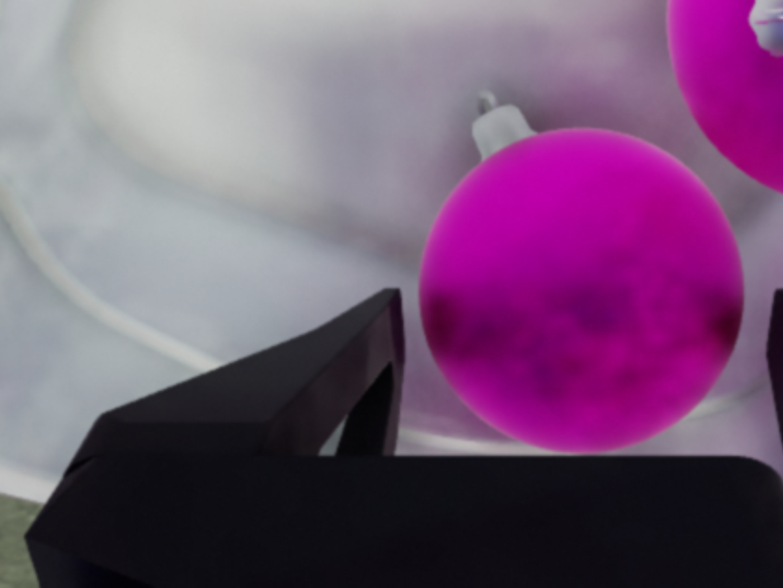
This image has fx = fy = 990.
| distance camera to pixel x=183, y=265 | 7 inches. |
| up-down alignment to pixel x=149, y=25, tool frame | 2 inches up. |
| claw alignment to pixel x=183, y=265 | 3 inches left, 0 inches up. |
